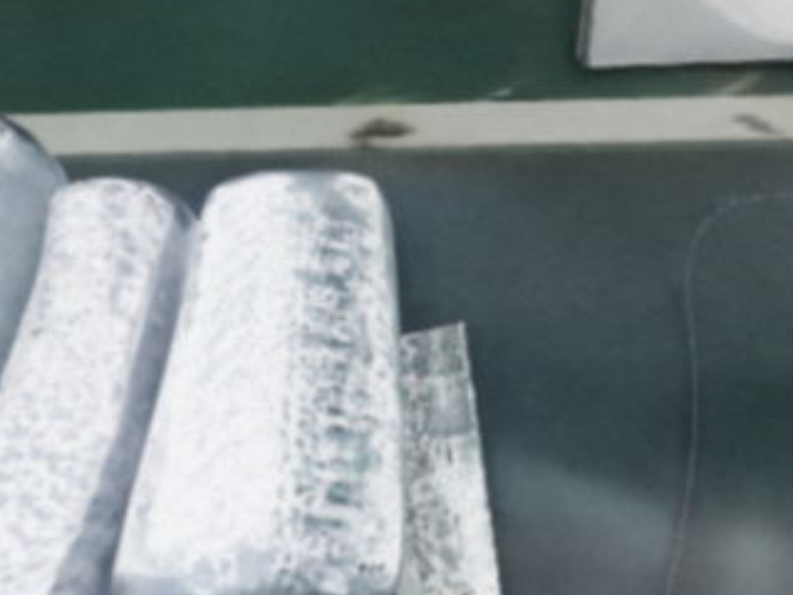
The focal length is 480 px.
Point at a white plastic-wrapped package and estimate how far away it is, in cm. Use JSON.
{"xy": [306, 400], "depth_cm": 15.2}
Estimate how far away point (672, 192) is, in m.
0.242
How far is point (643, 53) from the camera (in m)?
0.280
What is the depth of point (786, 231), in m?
0.228
